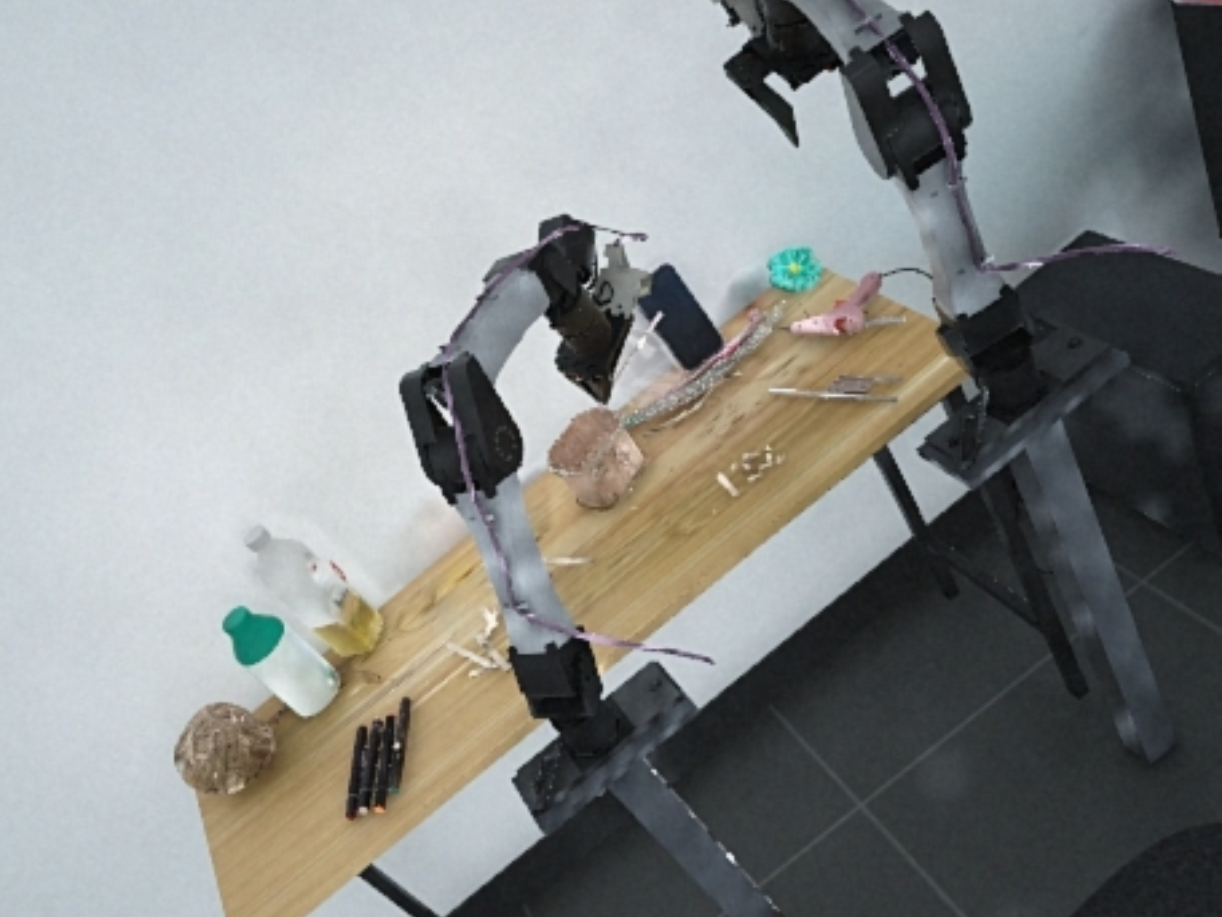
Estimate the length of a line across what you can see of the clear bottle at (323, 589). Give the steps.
Actual span ~ 9.1 cm
Edges: (297, 616), (342, 571)
Span in the image = sqrt((342 - 297)**2 + (616 - 571)**2) = 64 px
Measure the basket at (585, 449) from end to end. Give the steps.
Actual span ~ 12.3 cm
Edges: (568, 429), (629, 490)
Span in the image = sqrt((629 - 568)**2 + (490 - 429)**2) = 86 px
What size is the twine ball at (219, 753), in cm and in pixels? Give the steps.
Actual span ~ 12.9 cm
Edges: (196, 790), (248, 711)
Span in the image = sqrt((248 - 196)**2 + (790 - 711)**2) = 95 px
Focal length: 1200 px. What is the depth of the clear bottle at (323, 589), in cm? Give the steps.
Distance from the camera = focal length * actual span / span in the image = 1200 * 9.1 / 64 = 170.6 cm
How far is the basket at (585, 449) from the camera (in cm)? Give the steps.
Distance from the camera = focal length * actual span / span in the image = 1200 * 12.3 / 86 = 171.6 cm
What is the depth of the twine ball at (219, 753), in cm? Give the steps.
Distance from the camera = focal length * actual span / span in the image = 1200 * 12.9 / 95 = 162.9 cm
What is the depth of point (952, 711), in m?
2.041
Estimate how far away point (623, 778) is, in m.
1.390
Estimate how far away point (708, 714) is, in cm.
221.2
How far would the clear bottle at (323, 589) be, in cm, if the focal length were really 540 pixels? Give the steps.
Distance from the camera = focal length * actual span / span in the image = 540 * 9.1 / 64 = 76.8 cm
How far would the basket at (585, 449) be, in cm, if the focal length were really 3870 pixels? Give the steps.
Distance from the camera = focal length * actual span / span in the image = 3870 * 12.3 / 86 = 553.5 cm
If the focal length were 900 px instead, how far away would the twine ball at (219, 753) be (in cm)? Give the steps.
Distance from the camera = focal length * actual span / span in the image = 900 * 12.9 / 95 = 122.2 cm
